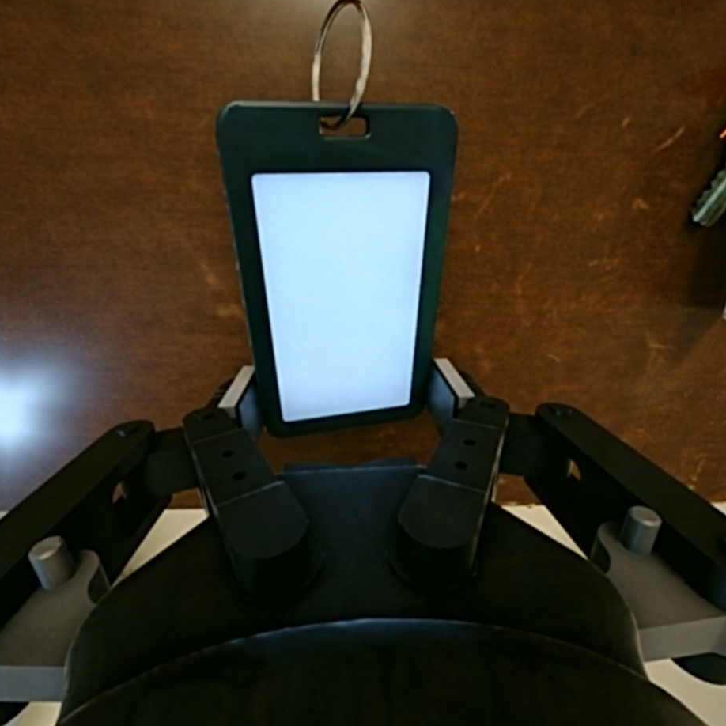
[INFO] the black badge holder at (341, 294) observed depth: 12.6 cm
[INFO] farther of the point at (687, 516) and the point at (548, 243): the point at (548, 243)
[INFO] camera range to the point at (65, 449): 19.8 cm
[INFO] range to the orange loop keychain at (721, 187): 16.4 cm
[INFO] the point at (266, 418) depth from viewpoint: 14.2 cm
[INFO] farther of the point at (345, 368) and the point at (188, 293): the point at (188, 293)
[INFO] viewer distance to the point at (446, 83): 14.9 cm
